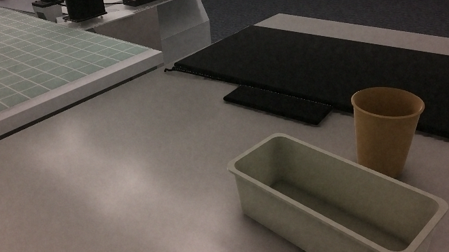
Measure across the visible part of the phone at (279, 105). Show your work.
Physical size ≈ 16.8 cm
Edges: (228, 93), (326, 116)
Size in the image = sqrt((326 - 228)^2 + (116 - 93)^2) = 101 px
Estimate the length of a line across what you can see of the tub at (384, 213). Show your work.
Physical size ≈ 19.6 cm
Edges: (227, 164), (428, 247)
Size in the image = sqrt((428 - 227)^2 + (247 - 164)^2) = 217 px
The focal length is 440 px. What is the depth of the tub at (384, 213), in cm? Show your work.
Depth = focal length * physical size / size in the image = 440 * 19.6 / 217 = 39.7 cm
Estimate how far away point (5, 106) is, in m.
0.73
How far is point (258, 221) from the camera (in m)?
0.47
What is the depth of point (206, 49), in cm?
94.3
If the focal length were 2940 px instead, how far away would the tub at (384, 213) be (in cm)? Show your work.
Depth = focal length * physical size / size in the image = 2940 * 19.6 / 217 = 265.5 cm
